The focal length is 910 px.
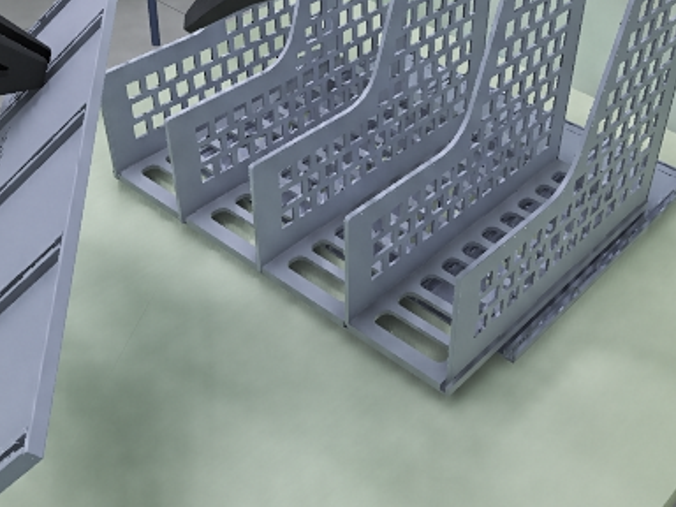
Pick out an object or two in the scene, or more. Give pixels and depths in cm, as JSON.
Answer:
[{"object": "grey slotted panel", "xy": [365, 323], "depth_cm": 57.8}]

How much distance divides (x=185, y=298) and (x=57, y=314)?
343 mm

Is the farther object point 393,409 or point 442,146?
point 442,146

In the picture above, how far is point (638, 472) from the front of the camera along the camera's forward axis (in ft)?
1.655

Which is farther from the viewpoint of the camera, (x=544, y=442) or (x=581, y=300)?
(x=581, y=300)

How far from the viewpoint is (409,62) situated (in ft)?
2.790

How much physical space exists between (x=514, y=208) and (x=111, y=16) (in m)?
0.349

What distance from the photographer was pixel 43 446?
0.792 ft

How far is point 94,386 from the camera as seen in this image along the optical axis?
22.08 inches

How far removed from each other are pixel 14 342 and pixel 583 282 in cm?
42.7

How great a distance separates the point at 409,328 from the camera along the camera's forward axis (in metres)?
0.592

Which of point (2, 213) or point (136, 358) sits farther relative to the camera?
point (136, 358)

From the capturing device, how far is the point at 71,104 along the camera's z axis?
383mm

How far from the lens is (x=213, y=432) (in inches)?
20.99

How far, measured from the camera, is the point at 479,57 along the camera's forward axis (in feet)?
2.322

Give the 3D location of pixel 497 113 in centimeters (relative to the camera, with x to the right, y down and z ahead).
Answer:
(10.7, -9.4, 60.2)

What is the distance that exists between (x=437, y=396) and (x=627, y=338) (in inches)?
5.36

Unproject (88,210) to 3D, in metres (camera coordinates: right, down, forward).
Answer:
(-0.183, -0.032, 0.689)
